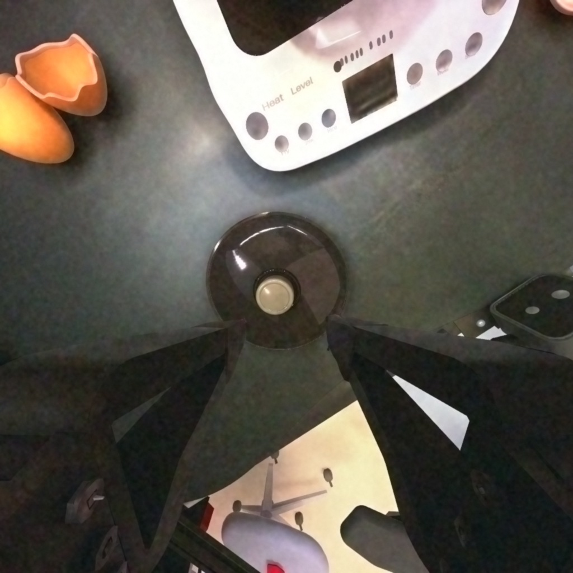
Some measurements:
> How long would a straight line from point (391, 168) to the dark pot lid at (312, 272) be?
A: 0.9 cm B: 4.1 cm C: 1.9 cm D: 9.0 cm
D
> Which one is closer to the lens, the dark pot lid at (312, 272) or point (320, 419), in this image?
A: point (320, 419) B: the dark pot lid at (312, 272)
B
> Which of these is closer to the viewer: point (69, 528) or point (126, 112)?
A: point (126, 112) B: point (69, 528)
B
